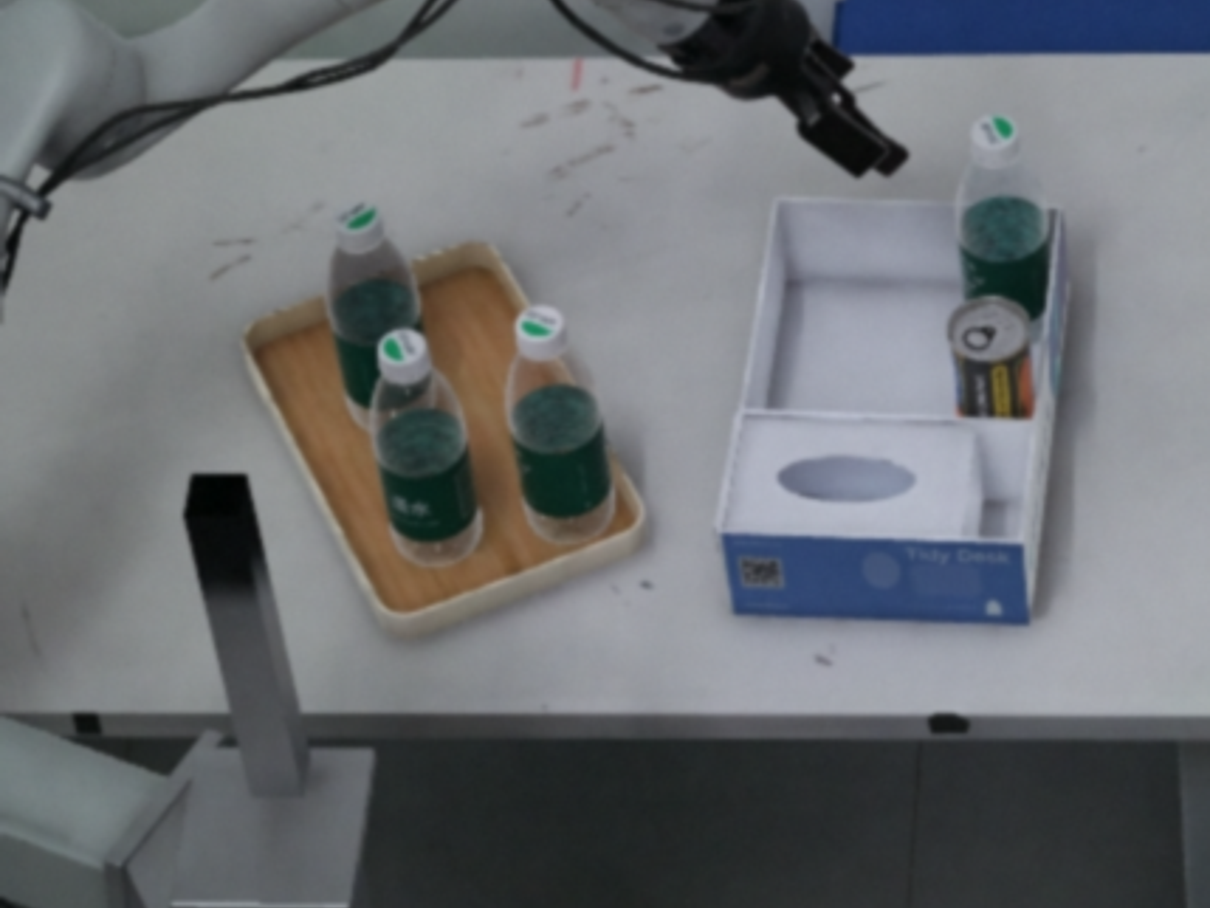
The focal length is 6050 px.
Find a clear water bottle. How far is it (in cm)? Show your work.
Position in the image: (430, 444)
Opposite edges: (378, 476), (470, 458)
Size in pixels = sqrt((470 - 378)**2 + (476 - 458)**2) = 94 px
Real size ~ 6.0 cm
Distance from the camera = focal length * real size / size in pixels = 6050 * 6.0 / 94 = 386.2 cm
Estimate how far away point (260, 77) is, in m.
4.29
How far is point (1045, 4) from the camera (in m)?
4.35
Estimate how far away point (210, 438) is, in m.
4.06
